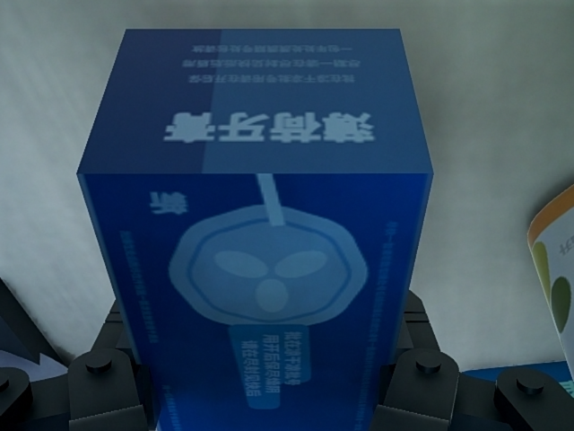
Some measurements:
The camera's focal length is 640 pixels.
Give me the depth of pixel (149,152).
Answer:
0.101 m
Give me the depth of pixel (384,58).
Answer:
0.120 m
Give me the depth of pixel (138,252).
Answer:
0.111 m
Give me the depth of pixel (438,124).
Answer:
0.211 m
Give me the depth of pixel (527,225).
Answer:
0.245 m
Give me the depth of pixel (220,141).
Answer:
0.103 m
